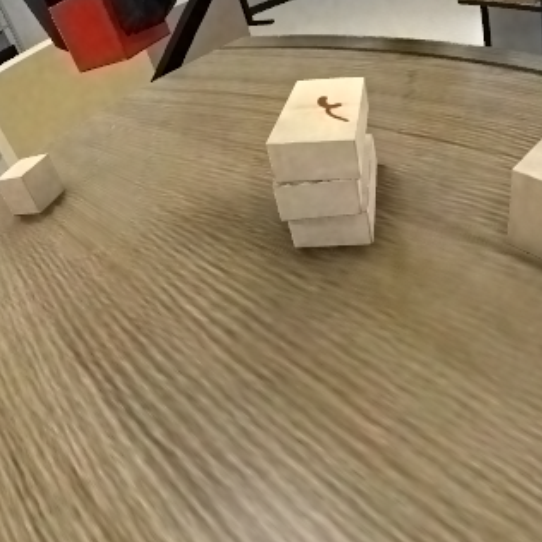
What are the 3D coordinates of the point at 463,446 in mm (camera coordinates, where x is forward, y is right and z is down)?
(102, 49, 42)

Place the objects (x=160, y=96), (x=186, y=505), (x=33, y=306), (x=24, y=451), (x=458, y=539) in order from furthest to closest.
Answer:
(x=160, y=96) → (x=33, y=306) → (x=24, y=451) → (x=186, y=505) → (x=458, y=539)

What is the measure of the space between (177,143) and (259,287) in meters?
0.163

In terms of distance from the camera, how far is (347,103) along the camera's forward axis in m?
0.160

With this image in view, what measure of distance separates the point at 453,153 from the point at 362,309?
103 mm

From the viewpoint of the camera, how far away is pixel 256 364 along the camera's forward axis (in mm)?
139

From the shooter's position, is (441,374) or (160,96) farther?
(160,96)

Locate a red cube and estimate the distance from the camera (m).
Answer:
(95, 43), 0.148 m

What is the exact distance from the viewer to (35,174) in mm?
259

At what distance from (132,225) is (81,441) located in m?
0.121

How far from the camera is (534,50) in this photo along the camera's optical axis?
150.7 centimetres

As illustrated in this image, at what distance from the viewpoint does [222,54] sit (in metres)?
0.456

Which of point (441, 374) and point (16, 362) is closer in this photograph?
point (441, 374)

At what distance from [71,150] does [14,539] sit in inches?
12.54

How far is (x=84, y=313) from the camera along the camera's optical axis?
0.180 meters

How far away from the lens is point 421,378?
0.396 feet

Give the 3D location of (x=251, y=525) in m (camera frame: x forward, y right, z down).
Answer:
(0.100, -0.004, 0.062)

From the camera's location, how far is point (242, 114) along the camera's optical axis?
298 mm
